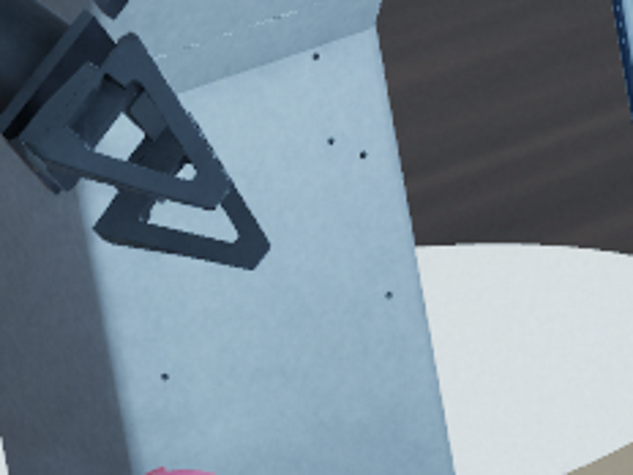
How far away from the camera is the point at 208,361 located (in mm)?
3177

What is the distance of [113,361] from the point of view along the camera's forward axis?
124.19 inches

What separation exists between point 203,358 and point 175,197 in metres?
0.483

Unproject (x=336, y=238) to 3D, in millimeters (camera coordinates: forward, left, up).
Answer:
(3206, -10, -1)

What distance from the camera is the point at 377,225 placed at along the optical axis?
321.8cm

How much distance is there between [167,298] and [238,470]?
10.2 cm

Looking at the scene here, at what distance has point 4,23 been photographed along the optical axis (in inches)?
108.62

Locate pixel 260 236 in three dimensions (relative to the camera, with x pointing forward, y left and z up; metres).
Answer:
(2.787, 0.025, 0.001)

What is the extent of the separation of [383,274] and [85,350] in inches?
6.41

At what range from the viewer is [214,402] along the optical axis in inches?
125.30

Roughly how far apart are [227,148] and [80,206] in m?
0.084

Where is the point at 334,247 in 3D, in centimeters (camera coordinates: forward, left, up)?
(320.6, -0.9, -0.5)

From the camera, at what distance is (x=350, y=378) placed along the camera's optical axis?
3.224 m

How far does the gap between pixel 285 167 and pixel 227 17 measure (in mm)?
104

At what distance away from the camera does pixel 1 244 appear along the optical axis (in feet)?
10.568

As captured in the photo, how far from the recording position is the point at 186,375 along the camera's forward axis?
3171 millimetres

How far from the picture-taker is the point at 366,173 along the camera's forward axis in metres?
3.209
